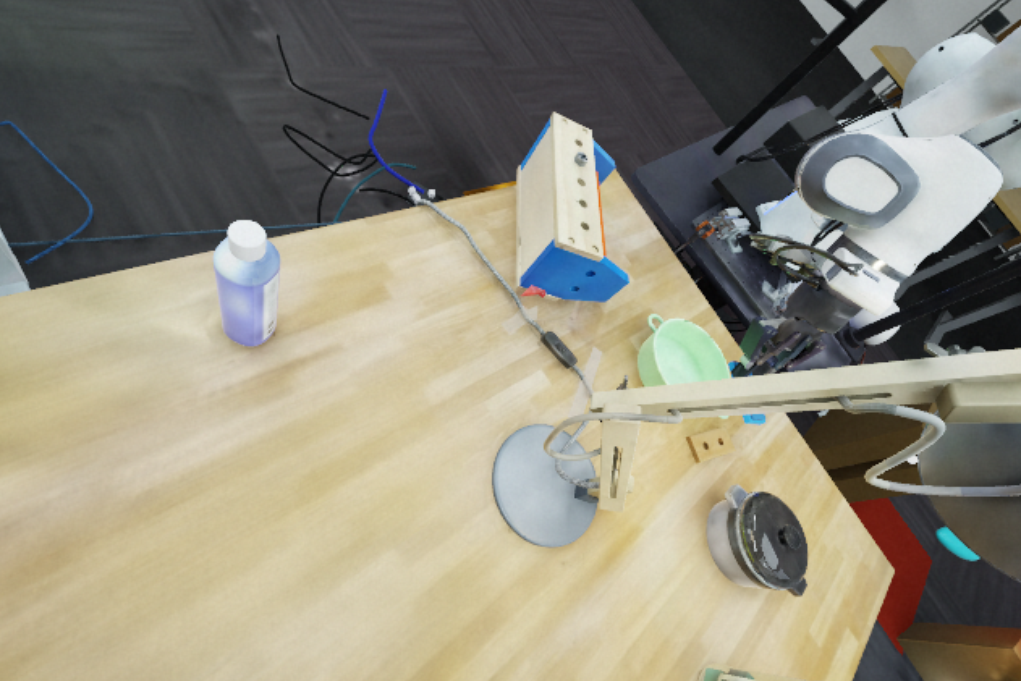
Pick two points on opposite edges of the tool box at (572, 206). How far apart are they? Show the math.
Physical size ≈ 27.3 cm
Opposite edges: (572, 121), (572, 300)
Apparent size = 300 − 121 = 179 px
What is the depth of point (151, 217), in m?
1.23
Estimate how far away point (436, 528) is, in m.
0.50
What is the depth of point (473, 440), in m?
0.56
